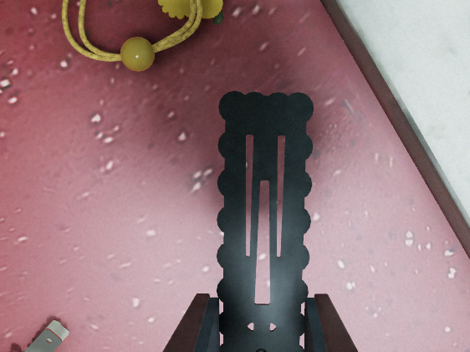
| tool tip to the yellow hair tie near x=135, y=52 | 12.1 centimetres |
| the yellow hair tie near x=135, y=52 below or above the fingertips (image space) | above |
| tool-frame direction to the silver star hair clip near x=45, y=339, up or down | down |
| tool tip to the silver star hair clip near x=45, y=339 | 12.4 centimetres |
